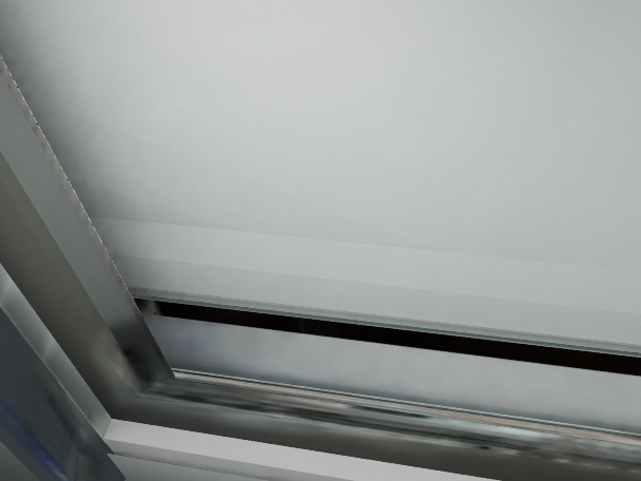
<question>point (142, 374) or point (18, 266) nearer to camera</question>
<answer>point (18, 266)</answer>
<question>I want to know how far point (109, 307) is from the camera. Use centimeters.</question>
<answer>67.3 cm</answer>
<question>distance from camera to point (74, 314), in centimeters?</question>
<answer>66.8 cm</answer>
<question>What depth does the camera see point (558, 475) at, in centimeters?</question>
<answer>70.2 cm</answer>
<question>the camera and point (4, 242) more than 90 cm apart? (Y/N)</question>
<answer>N</answer>
